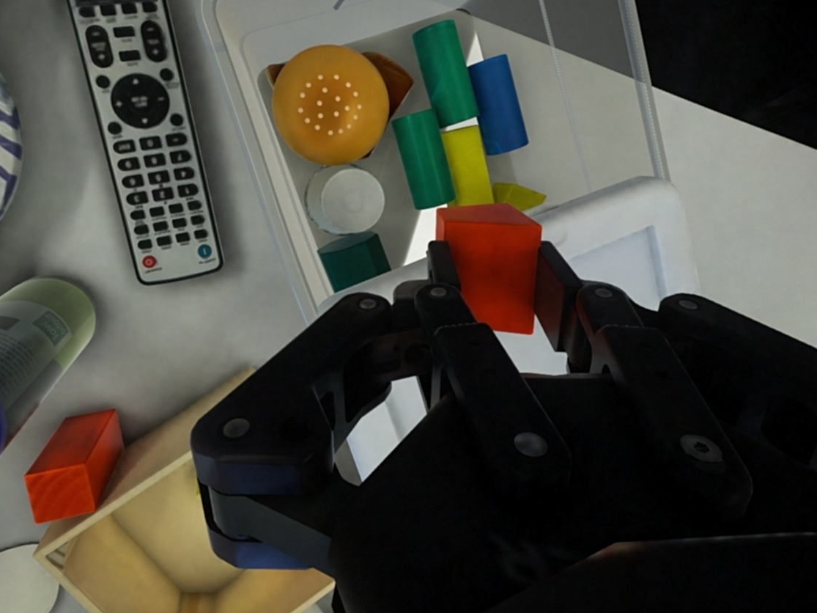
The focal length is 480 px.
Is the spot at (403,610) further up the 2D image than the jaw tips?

No.

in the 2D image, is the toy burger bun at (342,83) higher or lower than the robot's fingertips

Higher.

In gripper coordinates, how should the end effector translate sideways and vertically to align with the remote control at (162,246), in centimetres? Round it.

Left: 17 cm; down: 4 cm.

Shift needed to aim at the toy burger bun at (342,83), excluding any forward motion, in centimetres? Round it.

Left: 6 cm; up: 5 cm.

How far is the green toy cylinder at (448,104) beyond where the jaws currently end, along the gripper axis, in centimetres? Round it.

Approx. 16 cm.

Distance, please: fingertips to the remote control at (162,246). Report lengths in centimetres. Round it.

Approx. 20 cm.

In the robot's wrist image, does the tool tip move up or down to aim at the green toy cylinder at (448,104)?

Up.

